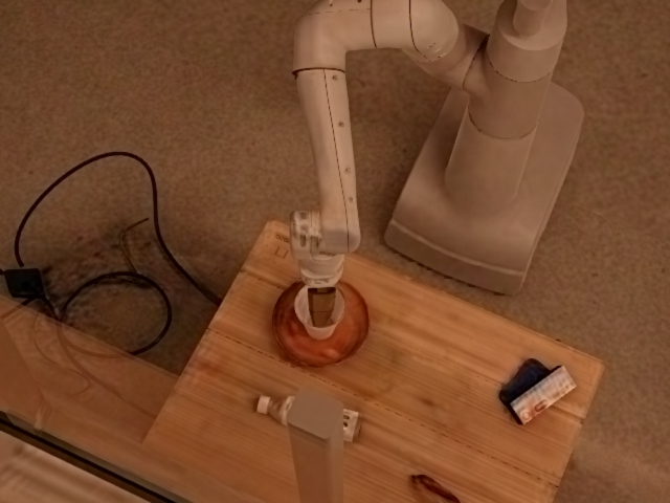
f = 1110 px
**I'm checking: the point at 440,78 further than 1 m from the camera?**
Yes

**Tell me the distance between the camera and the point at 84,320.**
2.87 m

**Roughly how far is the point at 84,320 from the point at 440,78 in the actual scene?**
1.17 m

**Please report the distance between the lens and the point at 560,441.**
2.30 m

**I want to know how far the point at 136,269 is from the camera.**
2.93 m

